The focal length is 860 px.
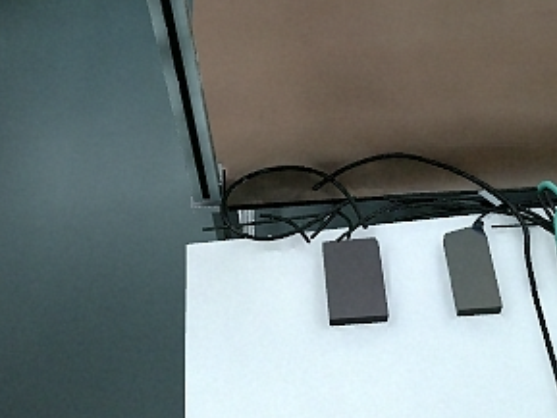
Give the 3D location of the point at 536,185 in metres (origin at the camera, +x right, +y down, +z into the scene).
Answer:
(0.376, -0.034, 1.246)

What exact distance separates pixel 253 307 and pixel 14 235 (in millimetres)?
1186

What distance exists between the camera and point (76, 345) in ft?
6.485

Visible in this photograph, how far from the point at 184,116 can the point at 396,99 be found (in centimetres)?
40.6

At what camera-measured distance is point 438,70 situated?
4.582ft

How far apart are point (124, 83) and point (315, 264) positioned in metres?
1.423

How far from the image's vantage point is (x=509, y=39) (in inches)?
56.27

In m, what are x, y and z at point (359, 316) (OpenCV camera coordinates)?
(0.107, 0.143, 1.127)

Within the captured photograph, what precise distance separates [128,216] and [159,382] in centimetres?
47.5

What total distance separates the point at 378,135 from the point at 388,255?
0.207 metres

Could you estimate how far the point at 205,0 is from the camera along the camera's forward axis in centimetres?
152.6

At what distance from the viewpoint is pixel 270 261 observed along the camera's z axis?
1211mm

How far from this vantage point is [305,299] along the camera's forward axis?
1.170 meters

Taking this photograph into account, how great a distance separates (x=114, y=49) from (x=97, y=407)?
1129mm

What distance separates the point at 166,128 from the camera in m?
2.359

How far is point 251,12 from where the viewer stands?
4.928 ft

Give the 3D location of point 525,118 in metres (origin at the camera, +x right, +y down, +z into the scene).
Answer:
(0.379, -0.139, 1.320)

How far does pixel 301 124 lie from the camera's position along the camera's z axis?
1.339 m
